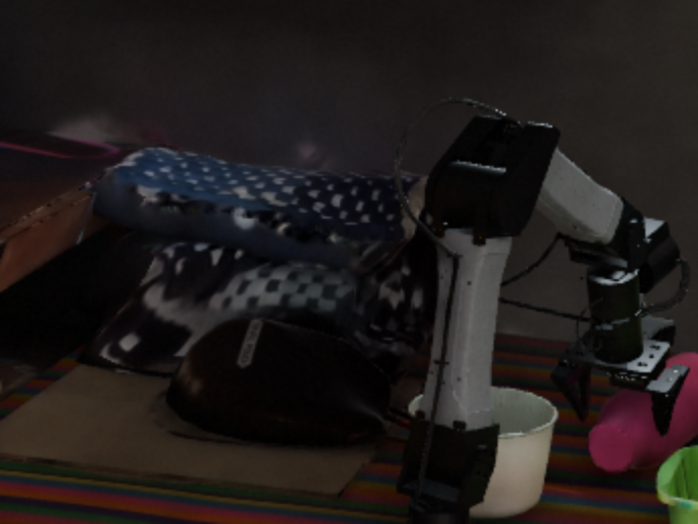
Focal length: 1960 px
Could you check which is nearer to the camera, point (468,128) or the black rounded bag at (225,379)?
point (468,128)

How much deeper does point (183,306) sit in the image than point (419,468)? No need to be exact.
around 0.6 metres

Calculate the distance from the black rounded bag at (225,379) to the beige sheet at (152,435). No need to be exact.
around 0.1 metres

Distance of point (468,128) relative to point (324,492)? No need to be exact.
around 0.5 metres

How far into the scene is the beige sheet at (152,435), counting from the camera? No need to be exact.
around 2.4 metres

What's the z-distance of point (152,488) from the camera? No need to be exact.
around 2.2 metres

Point (324,492) is how far from the camera? No need to be exact.
around 2.2 metres

Estimate how far from the lens point (383,346) is. No need to be exact.
around 2.6 metres

